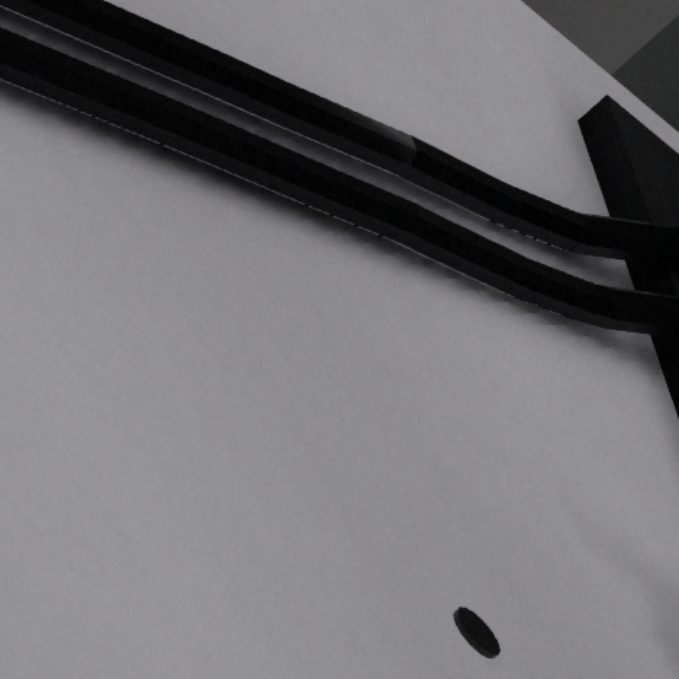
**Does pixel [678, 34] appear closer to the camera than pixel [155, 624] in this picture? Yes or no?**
No

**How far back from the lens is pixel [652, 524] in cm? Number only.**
57.6

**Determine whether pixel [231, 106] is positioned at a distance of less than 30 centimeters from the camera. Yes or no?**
No

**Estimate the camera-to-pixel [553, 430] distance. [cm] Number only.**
57.3

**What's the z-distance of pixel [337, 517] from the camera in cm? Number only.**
50.5

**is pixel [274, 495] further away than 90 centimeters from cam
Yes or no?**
No

